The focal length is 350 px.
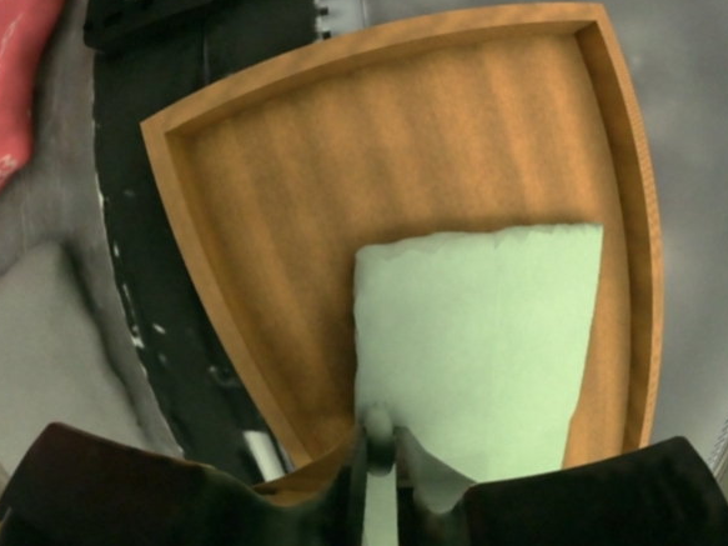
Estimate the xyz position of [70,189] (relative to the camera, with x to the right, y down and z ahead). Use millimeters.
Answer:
(-146, -39, 124)

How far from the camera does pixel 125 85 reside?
0.362 ft

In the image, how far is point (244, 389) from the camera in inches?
5.77

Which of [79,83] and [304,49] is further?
[79,83]

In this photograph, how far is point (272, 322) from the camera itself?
0.128 metres

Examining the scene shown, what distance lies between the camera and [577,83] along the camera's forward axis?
0.357 feet

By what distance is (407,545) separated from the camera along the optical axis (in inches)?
1.82

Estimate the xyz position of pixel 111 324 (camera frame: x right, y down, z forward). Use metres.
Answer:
(-0.128, 0.026, 0.141)

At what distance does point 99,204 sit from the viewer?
0.127 metres

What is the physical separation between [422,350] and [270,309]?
0.190 ft

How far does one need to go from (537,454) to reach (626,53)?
0.672 ft

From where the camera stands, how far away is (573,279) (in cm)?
11.7

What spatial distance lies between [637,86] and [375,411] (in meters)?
0.195

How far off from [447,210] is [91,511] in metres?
0.123

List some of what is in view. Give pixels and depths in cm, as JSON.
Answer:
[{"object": "wooden tray wall", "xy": [210, 109], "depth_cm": 9.2}]

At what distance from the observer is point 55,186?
0.402ft

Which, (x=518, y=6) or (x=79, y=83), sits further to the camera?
(x=79, y=83)

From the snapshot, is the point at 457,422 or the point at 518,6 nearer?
the point at 518,6
